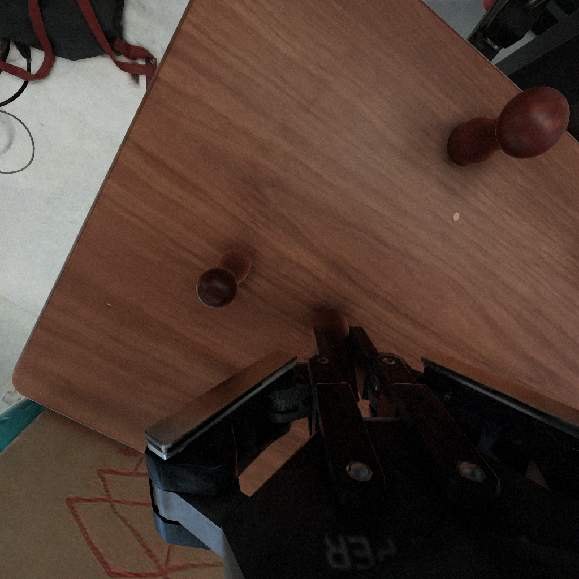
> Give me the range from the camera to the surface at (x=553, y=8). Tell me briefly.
Along the camera's viewing axis, the surface at (x=553, y=8) is 0.711 m out.
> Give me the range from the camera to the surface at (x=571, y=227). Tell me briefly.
Along the camera's viewing axis, the surface at (x=571, y=227) is 0.193 m out.
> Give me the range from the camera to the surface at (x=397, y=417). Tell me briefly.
Along the camera's viewing axis, the surface at (x=397, y=417) is 0.097 m out.
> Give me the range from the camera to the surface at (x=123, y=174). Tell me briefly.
Along the camera's viewing axis, the surface at (x=123, y=174) is 0.178 m out.
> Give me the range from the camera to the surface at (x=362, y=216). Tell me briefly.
Along the camera's viewing axis, the surface at (x=362, y=216) is 0.188 m out.
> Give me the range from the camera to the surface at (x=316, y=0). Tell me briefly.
Along the camera's viewing axis, the surface at (x=316, y=0) is 0.157 m out.
